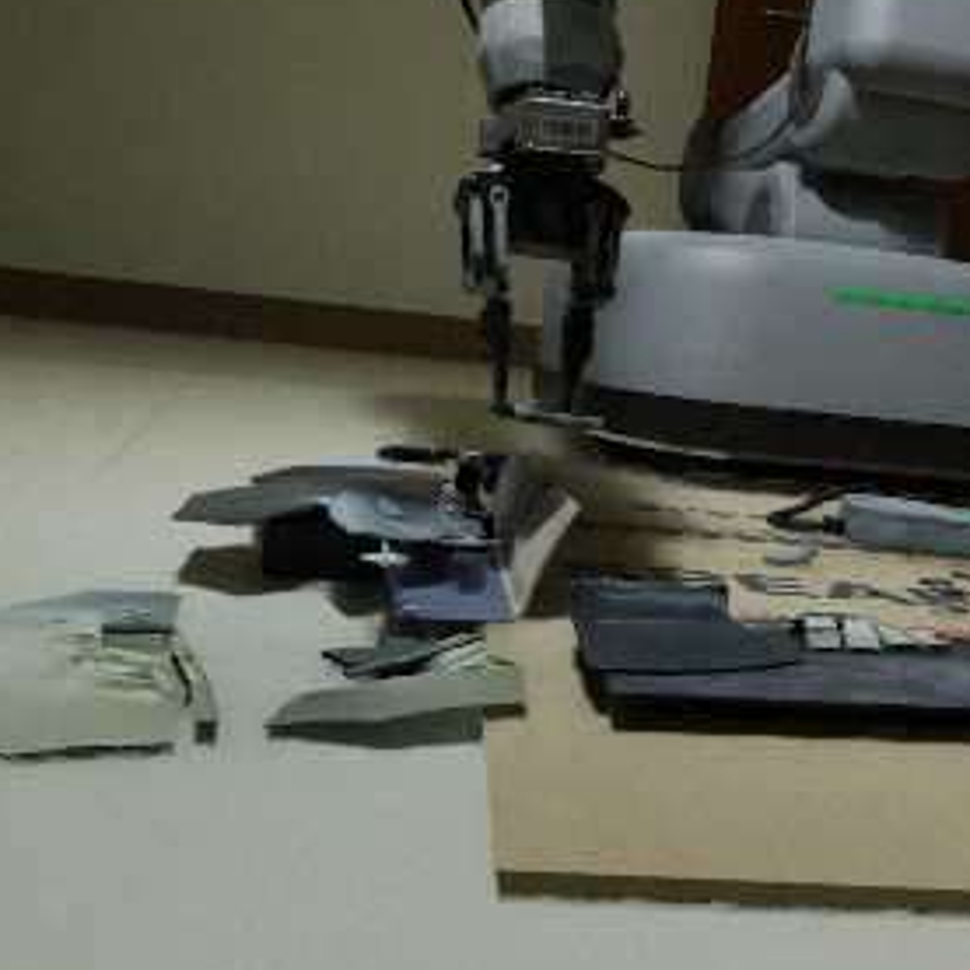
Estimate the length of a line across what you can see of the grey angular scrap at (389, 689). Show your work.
Physical span ≈ 9.0 cm
Opposite edges: (287, 703), (524, 672)
Apparent span = √((524 − 287)² + (703 − 672)²) = 239 px
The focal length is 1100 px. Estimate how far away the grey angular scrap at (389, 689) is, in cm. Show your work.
Depth = focal length × physical span / apparent span = 1100 × 9.0 / 239 = 41.4 cm
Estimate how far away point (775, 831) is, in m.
0.337
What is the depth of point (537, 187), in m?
0.581
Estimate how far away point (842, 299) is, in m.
1.070
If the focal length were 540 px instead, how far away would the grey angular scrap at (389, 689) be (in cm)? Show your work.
Depth = focal length × physical span / apparent span = 540 × 9.0 / 239 = 20.3 cm
